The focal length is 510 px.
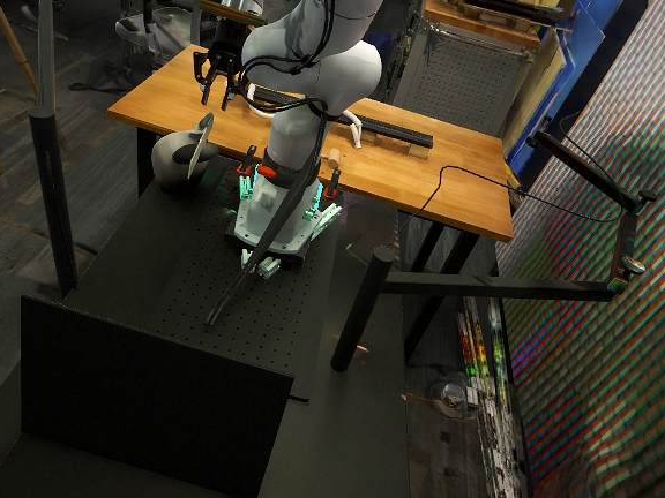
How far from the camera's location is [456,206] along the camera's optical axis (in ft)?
4.867

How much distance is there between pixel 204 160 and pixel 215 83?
2.347 ft

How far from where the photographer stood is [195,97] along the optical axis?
5.249 ft

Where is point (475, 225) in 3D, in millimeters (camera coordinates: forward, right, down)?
(1436, 396, -66)

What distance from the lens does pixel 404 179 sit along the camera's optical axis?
1529 mm

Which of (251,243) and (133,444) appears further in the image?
(251,243)

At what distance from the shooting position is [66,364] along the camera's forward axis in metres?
0.627

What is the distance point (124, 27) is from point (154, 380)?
7.805 feet

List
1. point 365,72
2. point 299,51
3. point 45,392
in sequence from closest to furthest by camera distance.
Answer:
point 45,392
point 299,51
point 365,72

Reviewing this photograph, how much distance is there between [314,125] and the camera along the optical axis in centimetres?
95.6

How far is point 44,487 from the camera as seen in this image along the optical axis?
0.648m

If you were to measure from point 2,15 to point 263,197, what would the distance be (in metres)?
1.701

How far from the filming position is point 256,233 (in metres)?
1.033

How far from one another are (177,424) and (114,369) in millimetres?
108

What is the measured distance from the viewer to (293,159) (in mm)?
999

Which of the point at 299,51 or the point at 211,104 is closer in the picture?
the point at 299,51

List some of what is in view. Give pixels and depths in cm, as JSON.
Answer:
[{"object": "black grooved rail", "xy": [418, 150], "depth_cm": 162.6}, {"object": "rounded grey shell", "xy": [187, 153], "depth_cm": 105.8}]

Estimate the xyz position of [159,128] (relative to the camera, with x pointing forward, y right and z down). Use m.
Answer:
(1.436, -0.492, -0.345)
